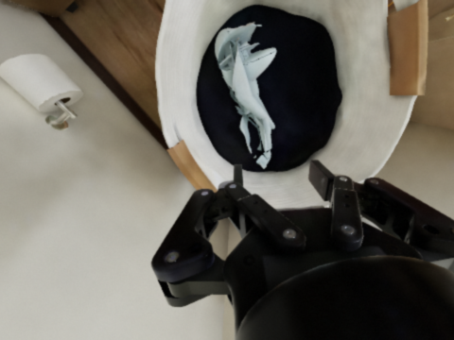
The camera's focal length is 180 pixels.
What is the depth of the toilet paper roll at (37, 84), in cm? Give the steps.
Real size ≈ 11.9 cm
Edge pixels: (24, 97), (57, 65)
Size in pixels = √((57 − 24)² + (97 − 65)²) = 46 px
Depth = focal length × real size / size in pixels = 180 × 11.9 / 46 = 46.6 cm
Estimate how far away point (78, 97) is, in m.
0.562
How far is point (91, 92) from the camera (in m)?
0.734
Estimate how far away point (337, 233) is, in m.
0.075
